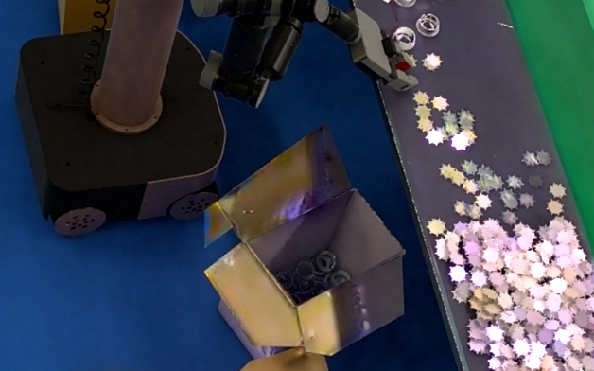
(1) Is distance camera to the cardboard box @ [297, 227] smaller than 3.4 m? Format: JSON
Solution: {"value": false}
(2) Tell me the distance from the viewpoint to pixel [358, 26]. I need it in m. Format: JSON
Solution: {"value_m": 3.80}
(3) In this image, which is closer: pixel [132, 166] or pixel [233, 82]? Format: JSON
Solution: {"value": "pixel [233, 82]"}
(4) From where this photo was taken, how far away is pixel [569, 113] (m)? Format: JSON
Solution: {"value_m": 4.11}
